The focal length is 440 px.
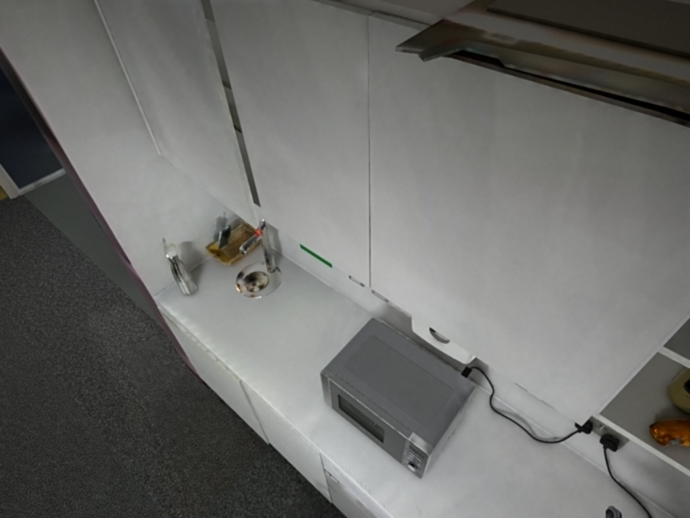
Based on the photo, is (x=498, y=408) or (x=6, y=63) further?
(x=498, y=408)

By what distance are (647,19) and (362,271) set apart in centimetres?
80.9

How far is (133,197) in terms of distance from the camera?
5.775 ft

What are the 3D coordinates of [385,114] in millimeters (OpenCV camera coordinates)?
(75, -267, 820)

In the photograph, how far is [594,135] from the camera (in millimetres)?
590

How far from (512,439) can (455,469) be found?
0.240 metres

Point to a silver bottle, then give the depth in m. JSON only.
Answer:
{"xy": [184, 282], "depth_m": 2.017}

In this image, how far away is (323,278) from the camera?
2.099 meters

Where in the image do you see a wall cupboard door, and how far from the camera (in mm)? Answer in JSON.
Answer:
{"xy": [156, 56], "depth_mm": 1242}

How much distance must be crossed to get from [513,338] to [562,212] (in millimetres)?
363

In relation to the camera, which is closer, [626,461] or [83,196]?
[626,461]

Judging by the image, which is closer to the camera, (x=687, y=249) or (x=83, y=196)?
(x=687, y=249)

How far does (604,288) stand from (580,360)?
0.675ft

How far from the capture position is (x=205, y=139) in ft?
4.347

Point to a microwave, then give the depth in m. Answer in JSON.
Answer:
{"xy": [374, 381], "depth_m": 1.484}

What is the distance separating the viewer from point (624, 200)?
61.5cm

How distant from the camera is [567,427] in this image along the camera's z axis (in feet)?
4.947

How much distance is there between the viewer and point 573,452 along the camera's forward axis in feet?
5.089

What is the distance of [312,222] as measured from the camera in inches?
49.49

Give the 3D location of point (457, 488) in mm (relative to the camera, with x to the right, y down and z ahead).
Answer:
(379, 769, 1491)
